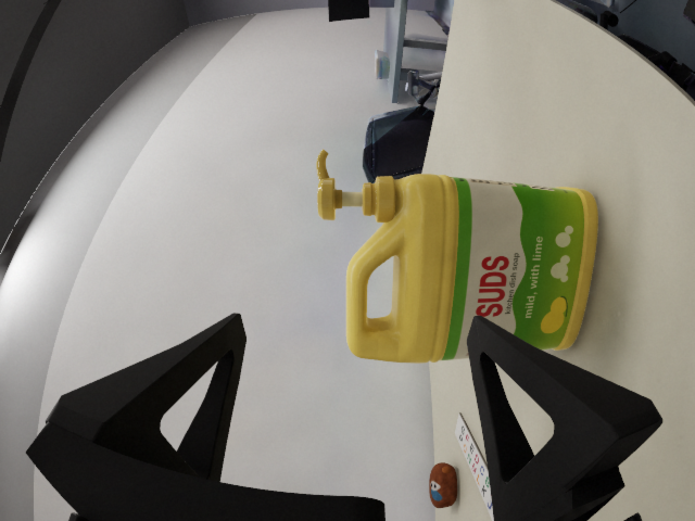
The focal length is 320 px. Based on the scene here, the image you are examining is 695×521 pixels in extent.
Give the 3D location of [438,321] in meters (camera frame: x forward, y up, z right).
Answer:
(0.222, -0.045, 0.067)

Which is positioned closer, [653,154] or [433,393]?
[653,154]

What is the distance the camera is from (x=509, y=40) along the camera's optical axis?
30.5cm

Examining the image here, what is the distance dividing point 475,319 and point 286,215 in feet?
3.295

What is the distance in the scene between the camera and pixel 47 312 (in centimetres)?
84.7

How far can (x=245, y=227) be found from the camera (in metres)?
1.040

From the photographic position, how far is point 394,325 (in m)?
0.249

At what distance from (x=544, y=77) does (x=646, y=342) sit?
27.7 cm

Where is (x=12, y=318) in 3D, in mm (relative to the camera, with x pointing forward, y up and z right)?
(817, -260, -1499)

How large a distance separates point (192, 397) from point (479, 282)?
81.7 cm

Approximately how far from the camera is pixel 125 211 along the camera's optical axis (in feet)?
3.630

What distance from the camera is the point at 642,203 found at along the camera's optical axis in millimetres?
153

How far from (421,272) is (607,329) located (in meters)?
0.168

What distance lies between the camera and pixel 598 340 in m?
0.200

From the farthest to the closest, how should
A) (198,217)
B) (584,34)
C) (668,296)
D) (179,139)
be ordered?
(179,139), (198,217), (584,34), (668,296)

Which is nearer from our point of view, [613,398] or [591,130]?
[613,398]

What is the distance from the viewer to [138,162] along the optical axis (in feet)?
4.209

